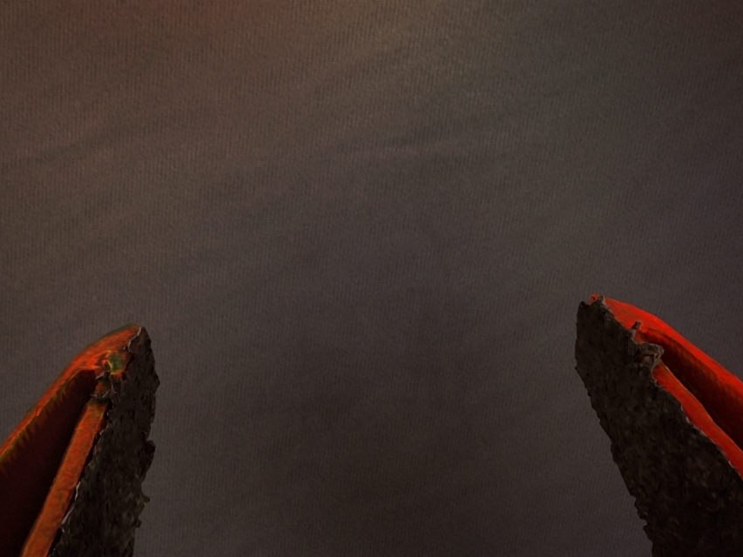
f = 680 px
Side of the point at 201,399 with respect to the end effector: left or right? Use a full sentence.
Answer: To line up with the point at 201,399, the gripper must shift left.
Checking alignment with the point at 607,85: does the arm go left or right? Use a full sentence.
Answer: Relative to the end effector, the point at 607,85 falls on the right.
